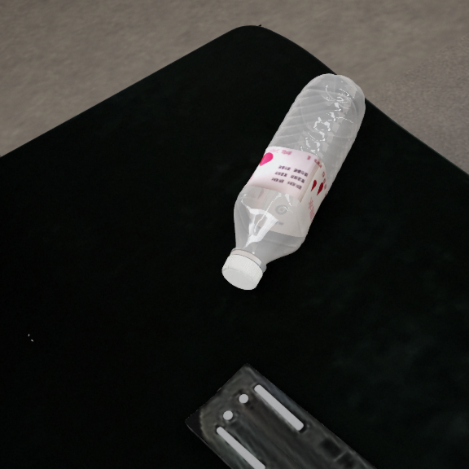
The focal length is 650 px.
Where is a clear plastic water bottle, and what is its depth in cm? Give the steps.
Pixel: (295, 164)
Endpoints: (263, 154), (329, 188)
Apparent size = sqrt((329 - 263)**2 + (188 - 154)**2) = 74 px
Actual size ~ 6.6 cm
Distance from the camera = focal length * actual size / apparent size = 650 * 6.6 / 74 = 58.0 cm
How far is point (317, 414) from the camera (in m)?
0.473
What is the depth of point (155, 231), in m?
0.616
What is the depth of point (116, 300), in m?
0.575
